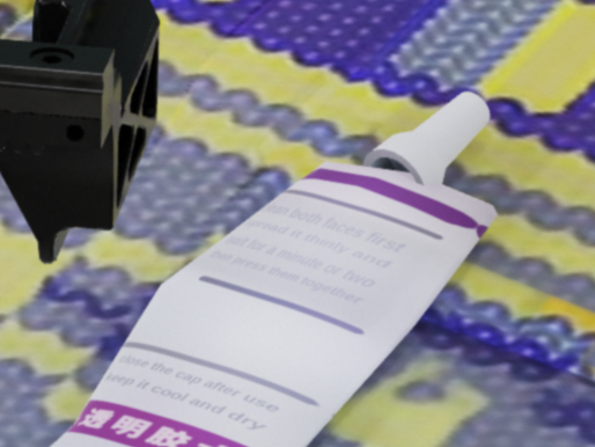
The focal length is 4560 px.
Tell me how far into the scene the white glue tube located at (214, 365) sits, measured from the camera. Round it.
85 cm
Is the point at (295, 364) less than 200 cm from the camera? (yes/no)
yes
The point at (168, 299) closer than 60 cm to the lens? (yes/no)
no
Find out if the point at (35, 210) is farther than 100 cm from the camera
(yes/no)
no
